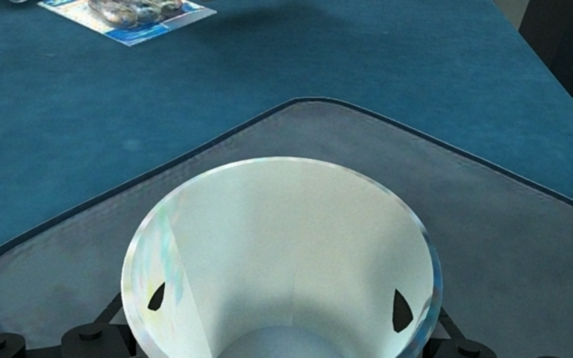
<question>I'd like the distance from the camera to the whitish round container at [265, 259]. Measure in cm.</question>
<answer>17.2cm</answer>
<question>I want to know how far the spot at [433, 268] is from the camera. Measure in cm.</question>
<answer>11.6cm</answer>
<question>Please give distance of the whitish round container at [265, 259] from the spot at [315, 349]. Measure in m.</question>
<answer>0.045m</answer>
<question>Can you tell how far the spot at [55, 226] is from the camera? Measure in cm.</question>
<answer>27.0cm</answer>
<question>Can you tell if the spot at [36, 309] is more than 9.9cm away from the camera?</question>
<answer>yes</answer>
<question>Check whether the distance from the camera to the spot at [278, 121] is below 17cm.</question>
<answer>no</answer>
